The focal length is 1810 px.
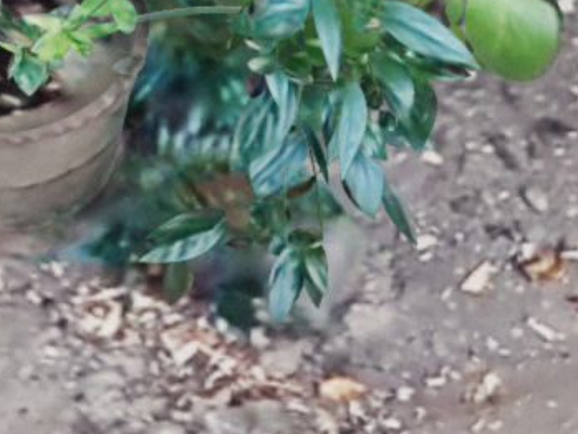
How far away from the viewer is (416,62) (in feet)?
4.290

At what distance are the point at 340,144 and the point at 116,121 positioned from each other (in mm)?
370

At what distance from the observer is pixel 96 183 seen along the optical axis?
159.3cm

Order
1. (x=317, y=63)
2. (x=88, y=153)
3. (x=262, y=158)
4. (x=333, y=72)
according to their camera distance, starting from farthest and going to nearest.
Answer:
(x=88, y=153) → (x=262, y=158) → (x=317, y=63) → (x=333, y=72)

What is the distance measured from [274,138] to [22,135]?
10.10 inches

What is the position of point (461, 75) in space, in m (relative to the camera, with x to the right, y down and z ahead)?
(0.124, -0.102, 1.302)

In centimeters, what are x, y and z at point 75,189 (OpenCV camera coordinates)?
(-18.5, -2.4, 156.2)

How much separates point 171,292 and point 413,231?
20.4cm

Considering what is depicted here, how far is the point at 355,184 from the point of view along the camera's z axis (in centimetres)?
129.2

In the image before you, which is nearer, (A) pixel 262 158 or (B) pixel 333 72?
(B) pixel 333 72

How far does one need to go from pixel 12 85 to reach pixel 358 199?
348 millimetres

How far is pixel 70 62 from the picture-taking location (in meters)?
1.495

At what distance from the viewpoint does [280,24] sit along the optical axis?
46.07 inches

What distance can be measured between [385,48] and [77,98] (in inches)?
12.67

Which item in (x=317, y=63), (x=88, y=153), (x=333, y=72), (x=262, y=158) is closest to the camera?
(x=333, y=72)

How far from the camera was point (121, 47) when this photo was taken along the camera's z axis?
1.505 m

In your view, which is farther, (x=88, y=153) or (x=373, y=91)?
(x=88, y=153)

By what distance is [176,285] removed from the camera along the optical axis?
144.5cm

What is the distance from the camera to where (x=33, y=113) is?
1465mm

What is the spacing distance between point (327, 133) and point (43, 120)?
344 mm

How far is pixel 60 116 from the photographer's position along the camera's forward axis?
146.2 cm

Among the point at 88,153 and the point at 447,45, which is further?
the point at 88,153

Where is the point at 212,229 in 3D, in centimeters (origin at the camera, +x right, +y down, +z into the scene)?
(-5.9, 1.0, 139.3)
